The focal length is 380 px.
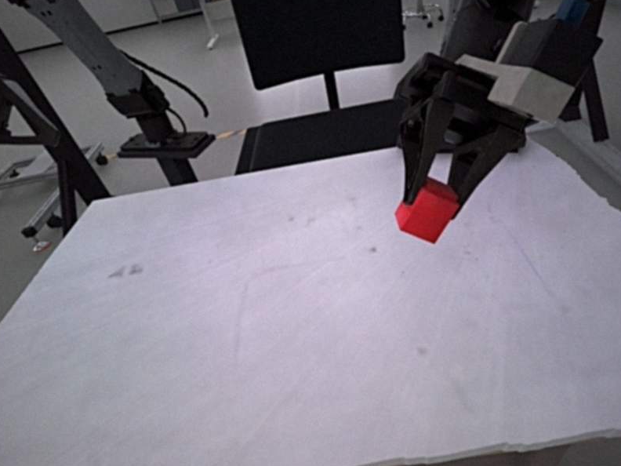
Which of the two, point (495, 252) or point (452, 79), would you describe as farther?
point (495, 252)

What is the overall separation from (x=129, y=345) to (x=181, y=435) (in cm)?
14.0

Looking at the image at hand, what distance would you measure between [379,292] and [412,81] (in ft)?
0.77

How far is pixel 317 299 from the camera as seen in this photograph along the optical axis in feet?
1.43

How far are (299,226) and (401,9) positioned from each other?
81.3cm

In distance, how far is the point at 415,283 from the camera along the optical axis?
421mm

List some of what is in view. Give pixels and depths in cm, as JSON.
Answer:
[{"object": "red toy building block", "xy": [426, 218], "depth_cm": 28.2}]

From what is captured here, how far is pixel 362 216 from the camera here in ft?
1.75

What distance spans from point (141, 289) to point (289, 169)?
31.4 cm

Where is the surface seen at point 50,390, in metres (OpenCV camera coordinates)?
(-0.276, 0.168, 0.418)

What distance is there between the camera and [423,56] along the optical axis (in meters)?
0.26

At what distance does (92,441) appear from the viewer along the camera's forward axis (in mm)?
363

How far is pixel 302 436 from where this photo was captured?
0.32m

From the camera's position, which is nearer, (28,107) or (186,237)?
(28,107)

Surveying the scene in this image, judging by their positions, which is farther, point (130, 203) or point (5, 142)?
point (130, 203)

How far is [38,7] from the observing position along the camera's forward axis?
0.56 meters

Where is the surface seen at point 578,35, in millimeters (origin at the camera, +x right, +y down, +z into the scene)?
(133, -98, 179)

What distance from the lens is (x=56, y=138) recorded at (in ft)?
1.16
